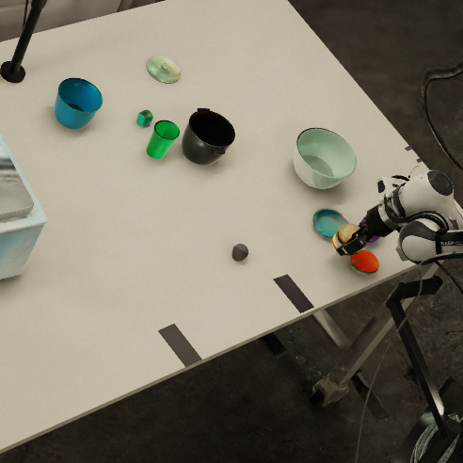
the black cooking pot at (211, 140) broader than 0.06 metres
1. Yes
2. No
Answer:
1. Yes
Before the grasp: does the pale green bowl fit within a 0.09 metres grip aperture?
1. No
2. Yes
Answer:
1. No
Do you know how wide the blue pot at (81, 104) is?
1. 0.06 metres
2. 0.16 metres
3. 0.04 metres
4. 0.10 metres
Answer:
4. 0.10 metres
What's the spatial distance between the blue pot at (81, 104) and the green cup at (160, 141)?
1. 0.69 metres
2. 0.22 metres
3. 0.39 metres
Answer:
2. 0.22 metres
